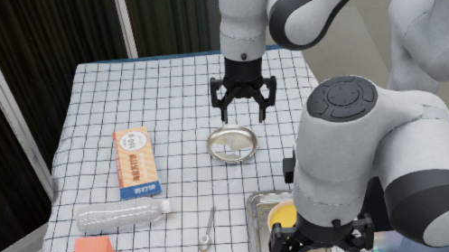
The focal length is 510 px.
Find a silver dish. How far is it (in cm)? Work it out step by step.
Pixel: (238, 139)
Opposite edges: (206, 143), (258, 143)
Apparent size = 258 − 206 = 52 px
True size ≈ 13.9 cm
Depth = focal length × true size ÷ apparent size = 510 × 13.9 ÷ 52 = 136.3 cm
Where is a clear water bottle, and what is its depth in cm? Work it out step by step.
Pixel: (148, 212)
Opposite edges: (76, 220), (161, 206)
Apparent size = √((161 − 76)² + (220 − 206)²) = 86 px
True size ≈ 19.5 cm
Depth = focal length × true size ÷ apparent size = 510 × 19.5 ÷ 86 = 115.6 cm
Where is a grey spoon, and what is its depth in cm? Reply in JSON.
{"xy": [207, 238], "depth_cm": 117.6}
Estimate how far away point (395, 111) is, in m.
0.530
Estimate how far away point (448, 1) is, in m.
0.972
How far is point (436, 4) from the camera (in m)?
0.986
